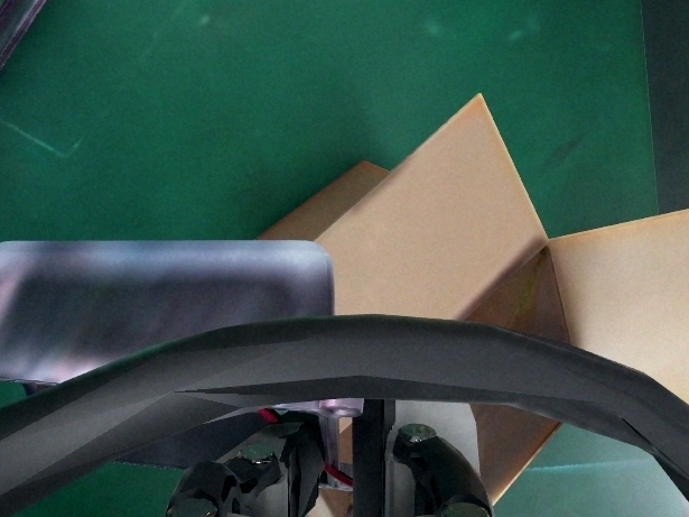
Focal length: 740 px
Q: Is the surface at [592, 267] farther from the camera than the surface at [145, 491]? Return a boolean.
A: false
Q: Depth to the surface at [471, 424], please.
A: approximately 6.2 inches
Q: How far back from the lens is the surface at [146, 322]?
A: approximately 6.0 inches
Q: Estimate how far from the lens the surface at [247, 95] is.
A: approximately 14.7 inches
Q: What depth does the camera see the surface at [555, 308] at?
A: approximately 13.6 inches
